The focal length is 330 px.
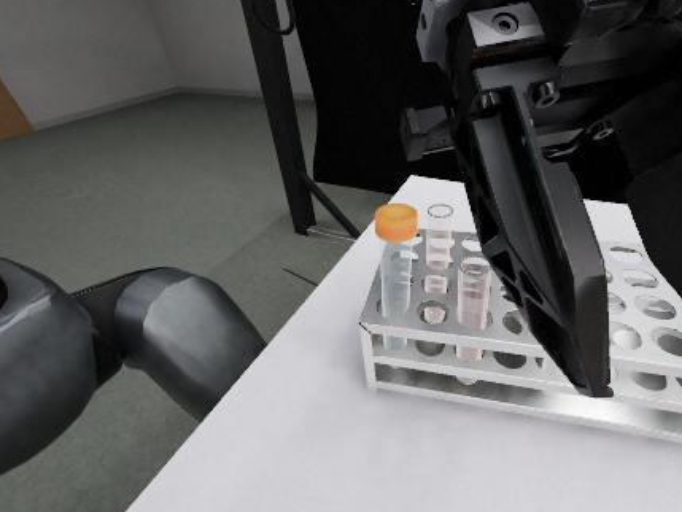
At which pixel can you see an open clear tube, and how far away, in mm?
(436, 224), 192 mm

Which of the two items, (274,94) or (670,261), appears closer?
(670,261)

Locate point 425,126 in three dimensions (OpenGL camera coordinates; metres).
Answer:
(0.027, 0.040, -0.102)

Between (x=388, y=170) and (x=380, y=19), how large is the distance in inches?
21.19

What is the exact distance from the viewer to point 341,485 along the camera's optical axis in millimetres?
183

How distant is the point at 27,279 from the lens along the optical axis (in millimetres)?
246

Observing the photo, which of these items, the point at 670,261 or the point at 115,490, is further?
the point at 115,490

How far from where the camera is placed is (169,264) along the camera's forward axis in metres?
1.590

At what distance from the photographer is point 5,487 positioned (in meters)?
0.873

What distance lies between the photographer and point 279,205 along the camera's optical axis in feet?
6.402

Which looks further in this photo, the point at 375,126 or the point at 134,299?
the point at 375,126

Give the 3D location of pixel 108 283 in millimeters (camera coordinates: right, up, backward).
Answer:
(-194, -25, -300)

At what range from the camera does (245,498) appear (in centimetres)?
18.6

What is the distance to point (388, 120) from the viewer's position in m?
1.316

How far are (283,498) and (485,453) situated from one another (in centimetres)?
12.0

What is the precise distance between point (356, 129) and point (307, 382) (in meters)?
1.338

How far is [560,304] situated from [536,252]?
13 millimetres

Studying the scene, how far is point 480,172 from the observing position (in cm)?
8.4

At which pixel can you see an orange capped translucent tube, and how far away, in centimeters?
[393, 266], 16.6 centimeters
